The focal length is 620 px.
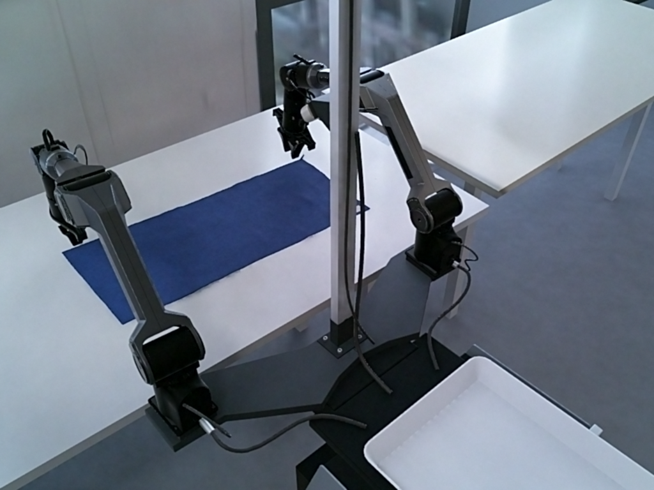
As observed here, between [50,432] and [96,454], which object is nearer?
[50,432]

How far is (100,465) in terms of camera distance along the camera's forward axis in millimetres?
1812

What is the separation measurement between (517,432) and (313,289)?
0.49m

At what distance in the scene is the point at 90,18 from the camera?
1755mm

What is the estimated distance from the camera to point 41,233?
143.4cm

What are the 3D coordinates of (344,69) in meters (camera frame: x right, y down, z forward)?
(0.023, -0.231, 0.821)

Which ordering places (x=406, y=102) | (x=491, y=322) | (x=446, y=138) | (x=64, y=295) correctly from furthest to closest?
(x=491, y=322)
(x=406, y=102)
(x=446, y=138)
(x=64, y=295)

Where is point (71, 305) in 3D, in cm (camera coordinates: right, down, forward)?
(-51.6, 12.2, 126.1)

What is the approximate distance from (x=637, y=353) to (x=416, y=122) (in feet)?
3.72

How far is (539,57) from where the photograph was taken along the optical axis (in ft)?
7.16

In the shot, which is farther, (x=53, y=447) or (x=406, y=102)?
(x=406, y=102)

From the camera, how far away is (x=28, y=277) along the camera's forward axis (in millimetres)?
1321

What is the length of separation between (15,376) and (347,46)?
832 millimetres

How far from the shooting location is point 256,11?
6.846 ft

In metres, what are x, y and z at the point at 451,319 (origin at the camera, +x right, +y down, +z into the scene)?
(0.449, 0.271, 2.254)

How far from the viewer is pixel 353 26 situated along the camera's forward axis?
2.609ft

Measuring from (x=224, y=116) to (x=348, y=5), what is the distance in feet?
4.97

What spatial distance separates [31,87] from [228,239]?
811mm

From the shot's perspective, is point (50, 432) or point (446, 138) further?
point (446, 138)

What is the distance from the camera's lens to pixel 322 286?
1306mm

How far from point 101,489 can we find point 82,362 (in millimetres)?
789

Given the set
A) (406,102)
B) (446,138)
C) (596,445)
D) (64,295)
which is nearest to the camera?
(596,445)

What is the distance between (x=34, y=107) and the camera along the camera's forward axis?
1.78 meters
